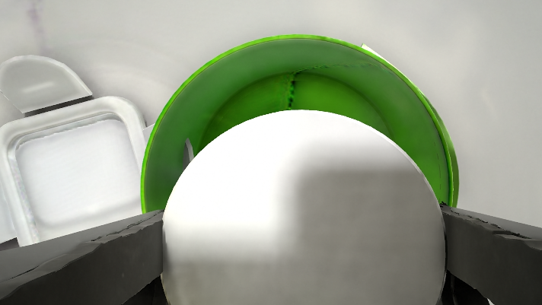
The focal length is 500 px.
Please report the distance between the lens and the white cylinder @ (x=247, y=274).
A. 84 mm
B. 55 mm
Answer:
A. 84 mm
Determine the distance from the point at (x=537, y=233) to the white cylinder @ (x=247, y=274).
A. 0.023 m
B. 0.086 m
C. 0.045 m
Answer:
C. 0.045 m
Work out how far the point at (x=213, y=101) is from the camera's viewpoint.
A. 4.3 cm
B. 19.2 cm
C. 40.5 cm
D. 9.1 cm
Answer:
B. 19.2 cm
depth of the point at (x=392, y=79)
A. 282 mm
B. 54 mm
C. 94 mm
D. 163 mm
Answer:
D. 163 mm
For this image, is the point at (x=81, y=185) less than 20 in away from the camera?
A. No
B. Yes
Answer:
B. Yes
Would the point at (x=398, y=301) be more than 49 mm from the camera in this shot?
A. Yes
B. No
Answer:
A. Yes
